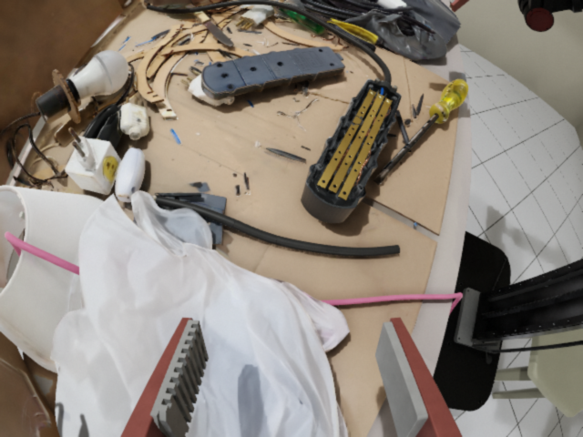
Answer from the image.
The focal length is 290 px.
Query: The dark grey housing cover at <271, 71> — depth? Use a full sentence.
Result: The image puts the dark grey housing cover at <271, 71> at a depth of 29.6 cm.
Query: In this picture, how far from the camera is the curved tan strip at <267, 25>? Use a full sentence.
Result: Measured from the camera, the curved tan strip at <267, 25> is 37.1 cm away.
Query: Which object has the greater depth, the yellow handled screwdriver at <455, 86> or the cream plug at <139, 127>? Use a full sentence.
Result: For the yellow handled screwdriver at <455, 86> versus the cream plug at <139, 127>, the deeper object is the yellow handled screwdriver.
